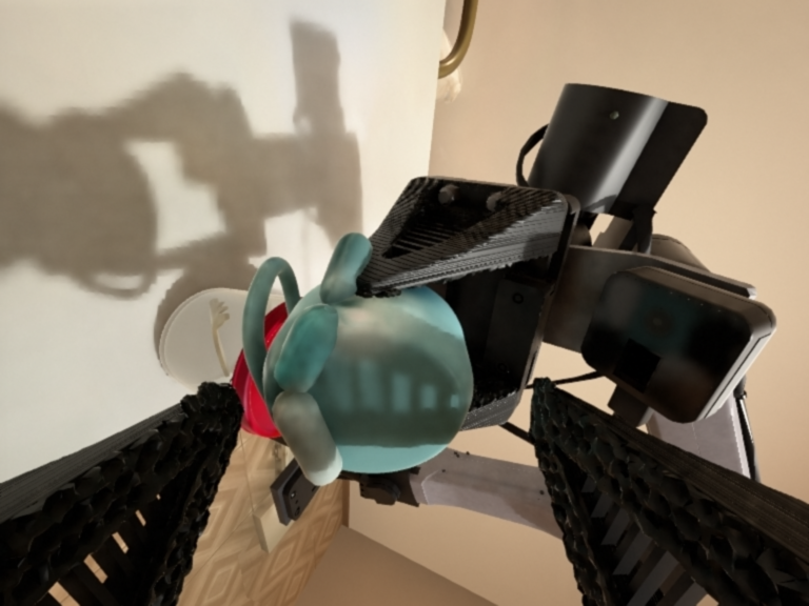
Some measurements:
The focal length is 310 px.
(1) What do the fingertips have to move, sideways, up/down and forward/back, to reach pixel (377, 116)?
Solution: left by 1.5 centimeters / up by 10.1 centimeters / forward by 40.0 centimeters
(2) I need to center on pixel (240, 376). Shift left or right?
Solution: left
(3) What's the distance between the gripper's fingertips and pixel (15, 201)?
Solution: 19.1 centimeters
(4) How far in front of the tool tip does pixel (240, 376) sit along the gripper's pointing direction, ignoring sideways offset?
Solution: 7.0 centimeters
